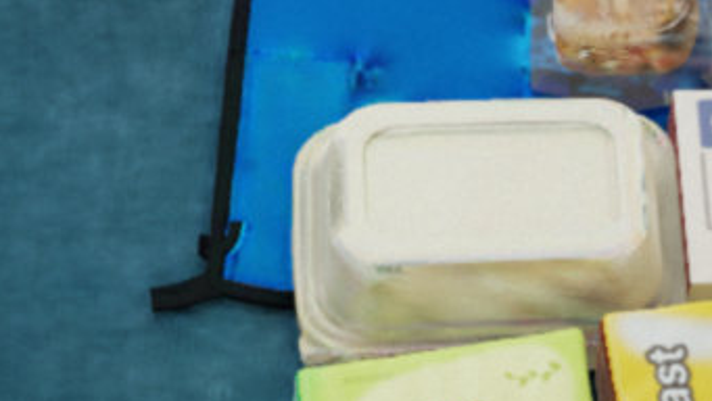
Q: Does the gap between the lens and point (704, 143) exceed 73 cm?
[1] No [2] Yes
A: [2] Yes
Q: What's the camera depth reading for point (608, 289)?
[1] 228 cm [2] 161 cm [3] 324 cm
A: [2] 161 cm
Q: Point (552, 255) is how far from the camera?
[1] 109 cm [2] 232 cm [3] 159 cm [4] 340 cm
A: [3] 159 cm
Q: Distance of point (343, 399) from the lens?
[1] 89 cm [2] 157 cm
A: [2] 157 cm
